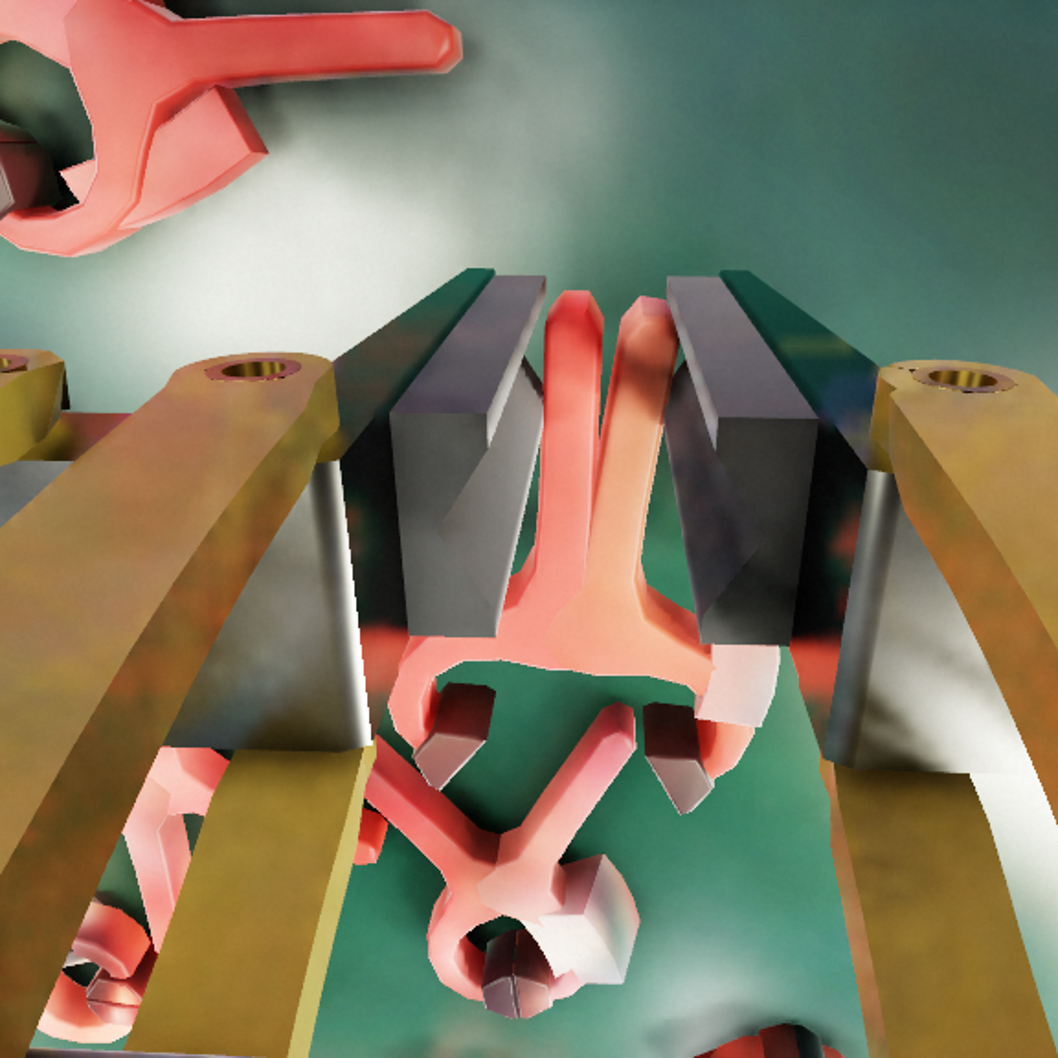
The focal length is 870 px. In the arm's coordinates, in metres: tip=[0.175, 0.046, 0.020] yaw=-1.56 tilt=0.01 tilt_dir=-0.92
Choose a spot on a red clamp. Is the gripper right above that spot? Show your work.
Red clamp: at (173, 131)
Spot straight below the gripper: (604, 300)
Offset right in the picture ≈ -0.072 m
Offset up in the picture ≈ 0.029 m
Picture right, in the arm's axes = (cos(yaw), sin(yaw)) = (cos(-1.56), sin(-1.56)) = (0.011, -1.000)
Picture up, in the arm's axes = (-sin(yaw), cos(yaw)) = (1.000, 0.011)
Move = offset right × picture right + offset up × picture up = -0.072 × (0.011, -1.000) + 0.029 × (1.000, 0.011) = (0.028, 0.072) m
Goal = tip + move = (0.175, 0.046) + (0.028, 0.072) = (0.203, 0.118) m
Length of the move = √(0.028² + 0.072²) = 0.077 m
Lined up (within 0.02 m)? 0.077 ≥ 0.02, so no
